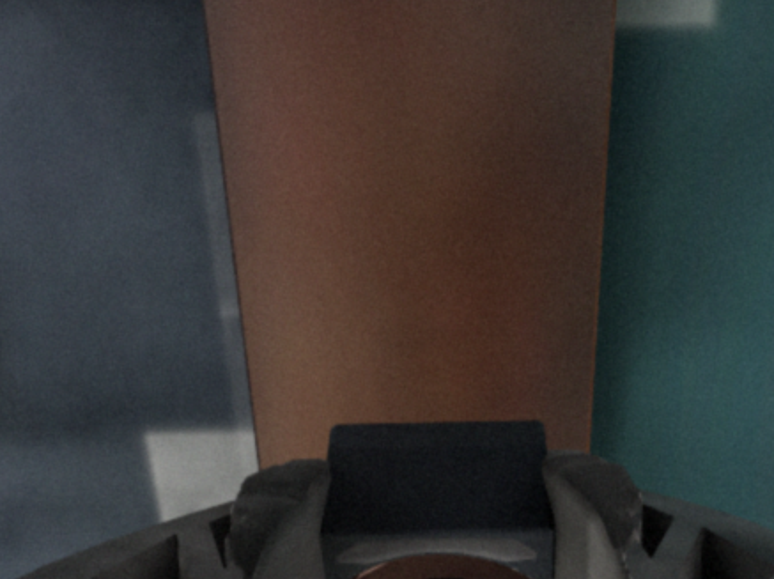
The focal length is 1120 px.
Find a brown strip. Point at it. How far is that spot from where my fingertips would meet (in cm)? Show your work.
Where the fingertips would meet: at (439, 528), depth ~ 11.6 cm
Brown strip: at (335, 123), depth ~ 13.3 cm
Forward = object depth - fingertip depth = 13.3 - 11.6 = 1.7 cm
Right of the fingertips ~ -1.2 cm
Down from the fingertips ~ -4.3 cm
Total distance = sqrt(forward**2 + right**2 + down**2) = sqrt(1.7**2 + (-1.2)**2 + (-4.3)**2) = 4.8 cm
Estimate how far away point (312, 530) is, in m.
0.102
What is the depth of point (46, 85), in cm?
95.7
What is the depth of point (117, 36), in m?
0.936
